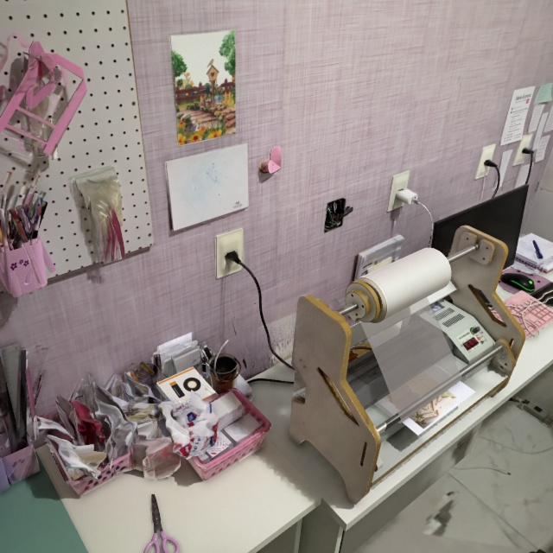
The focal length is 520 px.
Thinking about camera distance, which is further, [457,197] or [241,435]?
[457,197]

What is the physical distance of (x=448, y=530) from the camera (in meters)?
1.863

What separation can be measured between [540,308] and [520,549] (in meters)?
0.865

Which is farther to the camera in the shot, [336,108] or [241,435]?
[336,108]

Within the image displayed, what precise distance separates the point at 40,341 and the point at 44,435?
0.229 meters

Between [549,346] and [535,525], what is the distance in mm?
775

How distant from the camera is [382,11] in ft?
4.089

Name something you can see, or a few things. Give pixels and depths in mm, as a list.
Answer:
- printed card (460, 390): 1185 mm
- wooden-sided roll machine (312, 422): 1142 mm
- crumpled plastic bag (196, 441): 1102 mm
- white film roll (397, 308): 1046 mm

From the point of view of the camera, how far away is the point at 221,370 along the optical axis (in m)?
1.236

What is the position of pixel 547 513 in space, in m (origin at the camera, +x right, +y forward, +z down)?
(1.015, 1.933, 0.889)

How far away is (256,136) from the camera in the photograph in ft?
3.885

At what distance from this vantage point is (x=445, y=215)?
1.903 m

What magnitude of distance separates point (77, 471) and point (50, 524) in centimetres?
12.4

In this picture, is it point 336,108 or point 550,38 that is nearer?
point 336,108

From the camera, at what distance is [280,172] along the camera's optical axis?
1.281 m

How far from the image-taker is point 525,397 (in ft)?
7.843

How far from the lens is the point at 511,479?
205.1cm

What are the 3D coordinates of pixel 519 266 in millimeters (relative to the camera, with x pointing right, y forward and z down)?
(917, 1946, -37)
